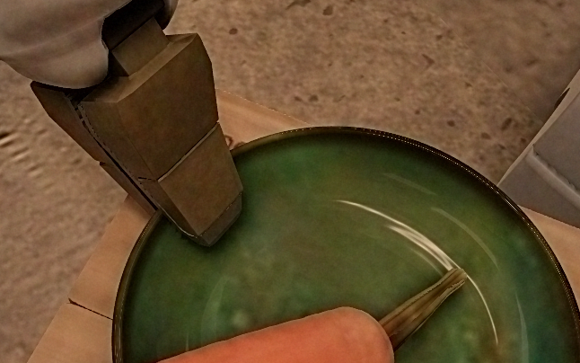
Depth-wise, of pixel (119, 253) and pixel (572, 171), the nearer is pixel (119, 253).
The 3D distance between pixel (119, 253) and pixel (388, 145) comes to 5.6 inches.
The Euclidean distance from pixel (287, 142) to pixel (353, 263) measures 2.6 inches.
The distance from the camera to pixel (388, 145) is 14.2 inches.
